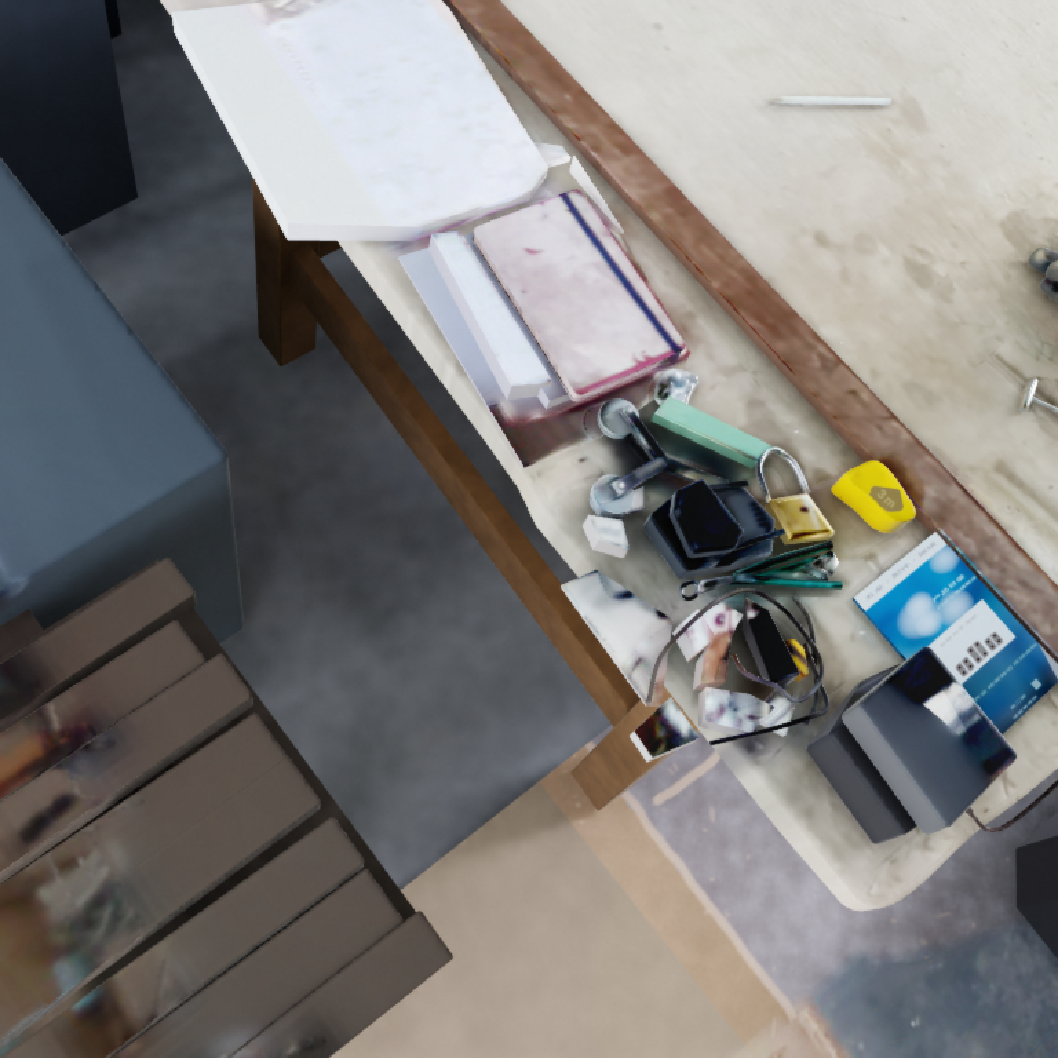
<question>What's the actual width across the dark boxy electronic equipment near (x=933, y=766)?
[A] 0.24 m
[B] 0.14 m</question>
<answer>[B]</answer>
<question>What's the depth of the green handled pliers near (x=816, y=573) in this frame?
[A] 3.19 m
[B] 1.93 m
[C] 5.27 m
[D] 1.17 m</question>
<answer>[D]</answer>
